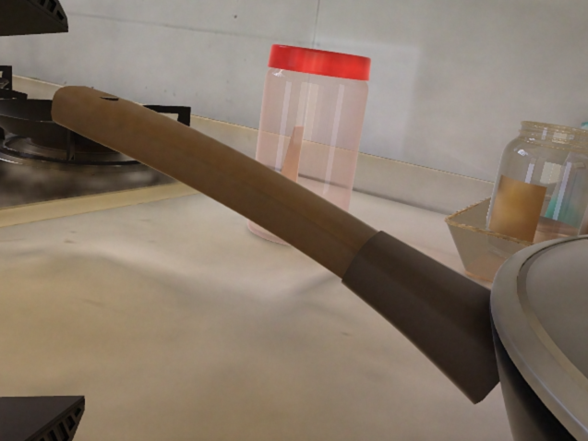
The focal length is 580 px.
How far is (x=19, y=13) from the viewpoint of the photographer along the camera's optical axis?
157 mm

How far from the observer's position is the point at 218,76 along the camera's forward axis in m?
0.956

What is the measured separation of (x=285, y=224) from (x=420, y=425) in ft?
0.469

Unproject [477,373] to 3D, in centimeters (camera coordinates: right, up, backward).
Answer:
(6.1, -5.1, -19.4)

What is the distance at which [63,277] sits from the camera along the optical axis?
41.3 centimetres

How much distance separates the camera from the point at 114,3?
1059mm

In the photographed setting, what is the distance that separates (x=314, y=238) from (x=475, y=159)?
1.911 ft

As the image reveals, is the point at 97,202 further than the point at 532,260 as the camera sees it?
Yes

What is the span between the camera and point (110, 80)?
43.16 inches

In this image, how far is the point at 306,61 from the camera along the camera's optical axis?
0.505 m

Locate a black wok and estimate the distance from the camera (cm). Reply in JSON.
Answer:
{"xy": [446, 333], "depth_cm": 19.8}

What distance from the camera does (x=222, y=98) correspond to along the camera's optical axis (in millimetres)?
959

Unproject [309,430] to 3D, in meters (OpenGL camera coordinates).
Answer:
(0.008, -0.101, -0.281)

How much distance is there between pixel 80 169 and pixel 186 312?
0.355 m

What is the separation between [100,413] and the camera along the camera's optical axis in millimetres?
272

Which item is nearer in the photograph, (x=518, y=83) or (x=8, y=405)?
(x=8, y=405)

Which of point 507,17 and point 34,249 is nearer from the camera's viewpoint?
point 34,249

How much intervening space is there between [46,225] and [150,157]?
1.029ft
